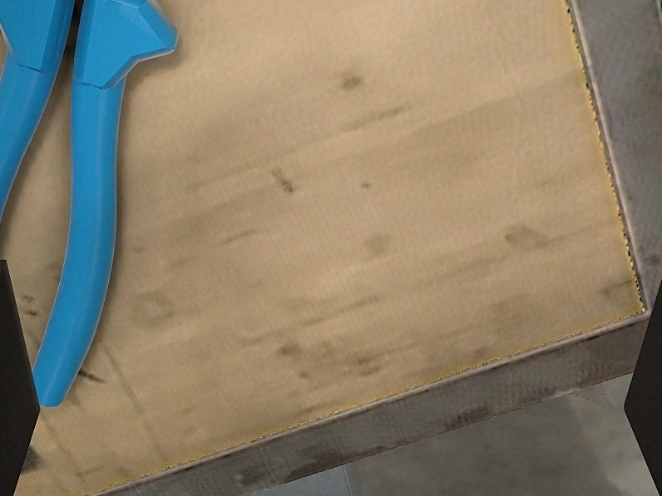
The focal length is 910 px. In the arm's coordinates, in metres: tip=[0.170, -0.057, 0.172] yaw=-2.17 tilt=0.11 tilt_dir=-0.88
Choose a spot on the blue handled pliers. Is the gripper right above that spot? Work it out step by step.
Blue handled pliers: at (94, 164)
Where the gripper would land: (299, 57)
Gap right in the picture ≈ -0.057 m
Gap up in the picture ≈ -0.025 m
Picture right, in the arm's axes = (cos(yaw), sin(yaw)) = (cos(-2.17), sin(-2.17)) = (-0.564, -0.826)
Picture up, in the arm's axes = (-sin(yaw), cos(yaw)) = (0.826, -0.564)
Move = gap right * picture right + gap up * picture up = -0.057 * (-0.564, -0.826) + (-0.025) * (0.826, -0.564) = (0.011, 0.061) m
Target = tip + move = (0.170, -0.057) + (0.011, 0.061) = (0.181, 0.004) m
Length of the move = sqrt(0.011^2 + 0.061^2) = 0.062 m
Lined up (within 0.02 m)? 0.062 >= 0.02, so no
